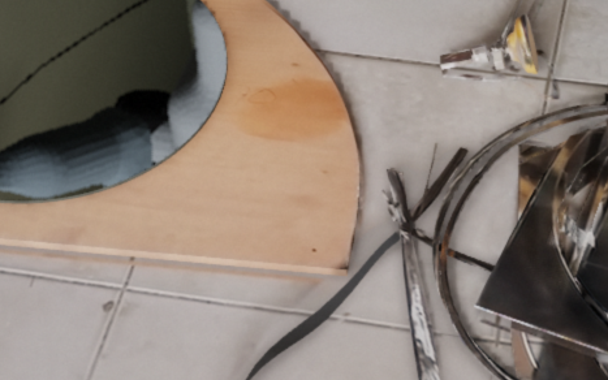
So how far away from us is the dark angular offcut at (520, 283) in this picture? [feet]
4.9
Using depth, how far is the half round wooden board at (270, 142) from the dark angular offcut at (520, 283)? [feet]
0.9
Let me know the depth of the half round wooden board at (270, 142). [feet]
5.3
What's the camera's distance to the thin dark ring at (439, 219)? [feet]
5.1
